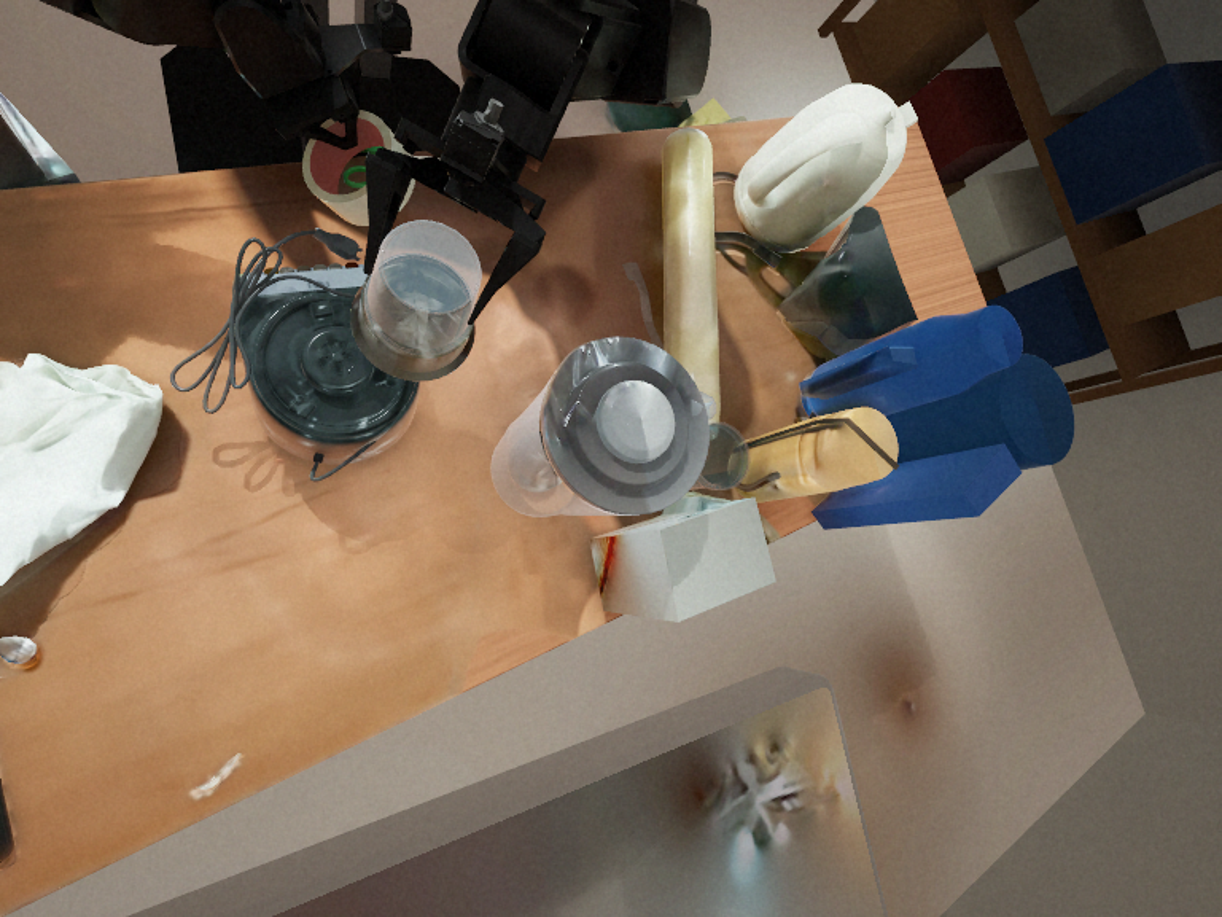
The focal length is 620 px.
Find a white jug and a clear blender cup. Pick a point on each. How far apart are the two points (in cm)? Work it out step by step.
White jug: at (863, 144), depth ≈ 72.5 cm
Clear blender cup: at (416, 287), depth ≈ 41.9 cm
Difference across the image ≈ 49.6 cm
Depth difference = 72.5 − 41.9 = 30.6 cm
Distance = √(difference across the image² + depth difference²) = √(49.6² + 30.6²) = 58.3 cm
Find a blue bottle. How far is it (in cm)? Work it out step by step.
Location: (899, 358)
Edge pixels: (802, 403), (1019, 330)
Span in the image = √((1019 − 802)² + (403 − 330)²) = 229 px
Real span ≈ 27.1 cm
Distance = focal length × real span ÷ span in the image = 620 × 27.1 ÷ 229 = 73.4 cm
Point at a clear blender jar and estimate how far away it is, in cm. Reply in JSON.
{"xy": [624, 435], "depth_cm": 45.3}
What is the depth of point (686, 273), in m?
0.758
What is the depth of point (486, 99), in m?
0.390
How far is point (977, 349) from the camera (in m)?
0.646
